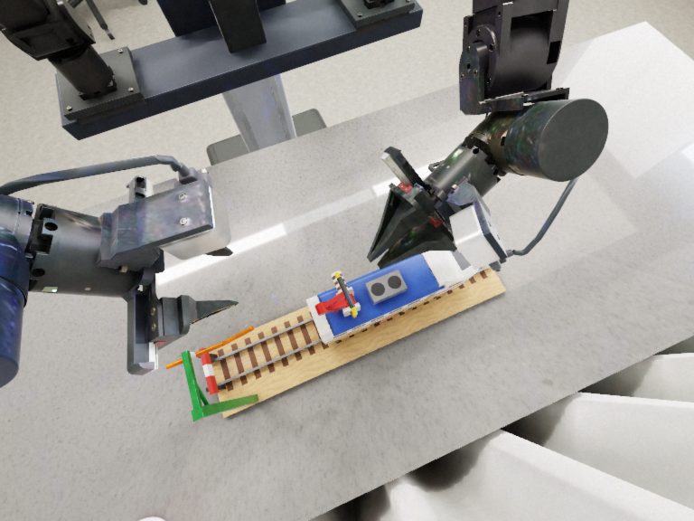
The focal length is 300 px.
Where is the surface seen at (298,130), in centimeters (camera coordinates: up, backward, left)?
(56.3, -131.9, 21.0)

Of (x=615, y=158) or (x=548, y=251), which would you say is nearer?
(x=548, y=251)

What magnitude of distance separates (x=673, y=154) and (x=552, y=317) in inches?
17.31

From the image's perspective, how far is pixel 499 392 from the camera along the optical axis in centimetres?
45.3

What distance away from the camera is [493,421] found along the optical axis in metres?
0.440

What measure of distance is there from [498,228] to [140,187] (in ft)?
1.750

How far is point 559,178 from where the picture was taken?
24.7 centimetres

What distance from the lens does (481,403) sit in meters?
0.448

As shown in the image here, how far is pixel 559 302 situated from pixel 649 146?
1.308 feet

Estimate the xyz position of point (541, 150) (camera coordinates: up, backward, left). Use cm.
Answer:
(8.5, -23.4, -15.0)

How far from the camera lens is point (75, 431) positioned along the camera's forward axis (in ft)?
1.471

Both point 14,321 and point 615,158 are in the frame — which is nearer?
point 14,321

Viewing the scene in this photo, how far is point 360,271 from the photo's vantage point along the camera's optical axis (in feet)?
1.718

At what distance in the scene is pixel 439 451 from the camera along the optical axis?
0.429 m

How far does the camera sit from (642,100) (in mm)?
640

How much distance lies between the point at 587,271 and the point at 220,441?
644mm

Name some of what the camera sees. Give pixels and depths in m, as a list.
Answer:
- pantograph [344, 302]: 0.377 m
